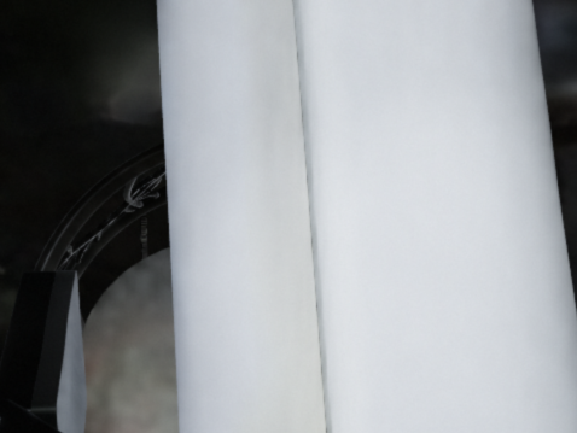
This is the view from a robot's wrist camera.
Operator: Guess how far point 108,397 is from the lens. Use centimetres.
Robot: About 47.4 cm.
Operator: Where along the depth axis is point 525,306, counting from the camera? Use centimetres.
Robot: Close to 13.9 cm.
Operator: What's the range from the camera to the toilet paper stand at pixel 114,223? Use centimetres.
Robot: 43.1 cm, roughly.
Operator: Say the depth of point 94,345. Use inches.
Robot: About 18.9 in.
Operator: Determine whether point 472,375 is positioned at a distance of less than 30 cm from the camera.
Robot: Yes
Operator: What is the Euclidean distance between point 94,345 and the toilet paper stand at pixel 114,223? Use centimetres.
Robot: That's roughly 7.3 cm.
